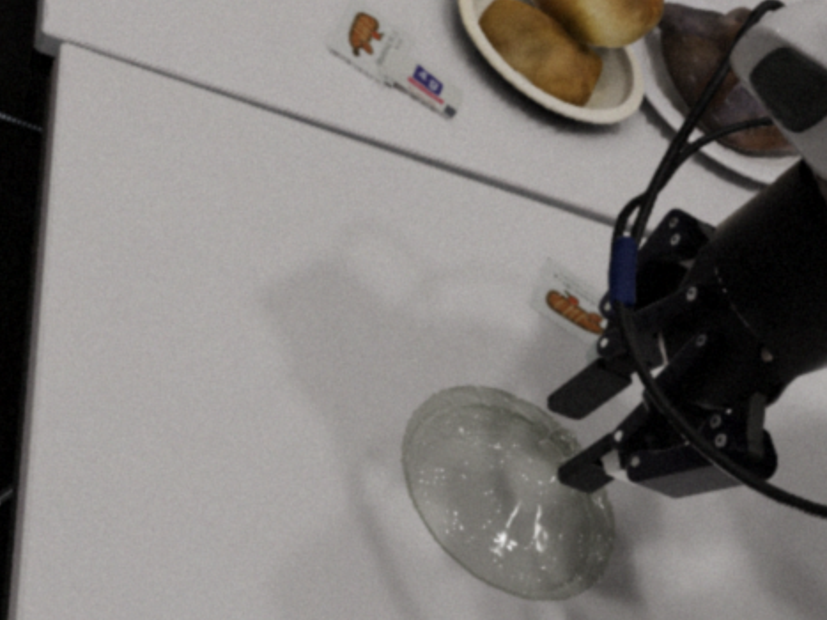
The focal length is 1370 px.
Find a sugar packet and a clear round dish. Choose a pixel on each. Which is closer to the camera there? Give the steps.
Sugar packet: at (417, 78), depth ≈ 83.4 cm
Clear round dish: at (514, 530), depth ≈ 64.6 cm
Comparison: 64.6 < 83.4
Answer: clear round dish
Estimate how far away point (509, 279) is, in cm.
78.1
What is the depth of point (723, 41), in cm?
95.8
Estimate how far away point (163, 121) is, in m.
0.727
